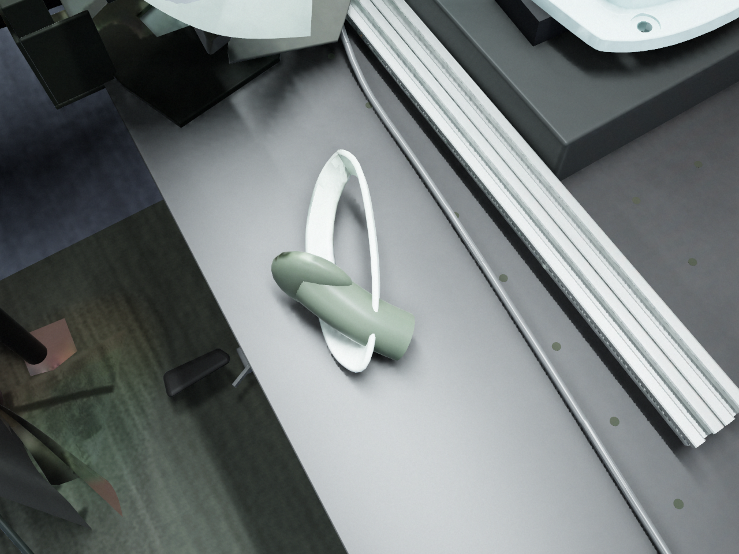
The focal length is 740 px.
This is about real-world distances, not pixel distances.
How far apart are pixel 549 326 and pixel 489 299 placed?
3.7 centimetres

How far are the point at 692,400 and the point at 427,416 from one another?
135mm

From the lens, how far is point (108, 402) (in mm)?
1278

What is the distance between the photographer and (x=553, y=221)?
42.8cm

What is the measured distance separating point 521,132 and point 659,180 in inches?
3.59

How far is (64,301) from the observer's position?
1.363 meters

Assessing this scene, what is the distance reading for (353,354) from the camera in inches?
15.84

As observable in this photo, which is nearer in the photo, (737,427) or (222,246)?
(737,427)

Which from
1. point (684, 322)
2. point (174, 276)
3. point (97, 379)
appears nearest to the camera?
point (684, 322)

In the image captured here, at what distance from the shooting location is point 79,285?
4.517 ft

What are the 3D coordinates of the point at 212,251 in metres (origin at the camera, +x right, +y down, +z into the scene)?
(-0.094, -0.015, 0.446)

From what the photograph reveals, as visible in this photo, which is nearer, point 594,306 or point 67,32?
point 594,306

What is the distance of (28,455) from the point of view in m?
1.224

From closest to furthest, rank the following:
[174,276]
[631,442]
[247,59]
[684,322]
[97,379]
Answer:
[631,442], [684,322], [247,59], [97,379], [174,276]

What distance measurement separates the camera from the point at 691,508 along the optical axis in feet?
1.232

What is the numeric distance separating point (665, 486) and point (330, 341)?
7.49 inches

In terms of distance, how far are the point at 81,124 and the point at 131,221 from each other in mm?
271

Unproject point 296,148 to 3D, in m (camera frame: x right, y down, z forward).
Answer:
(-0.047, -0.083, 0.478)

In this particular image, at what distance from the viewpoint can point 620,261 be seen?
41.5cm

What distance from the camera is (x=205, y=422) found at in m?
1.259

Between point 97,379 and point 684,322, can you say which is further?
point 97,379

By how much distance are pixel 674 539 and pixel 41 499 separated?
941 millimetres

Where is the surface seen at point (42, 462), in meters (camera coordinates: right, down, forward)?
(-0.537, 0.305, 1.221)
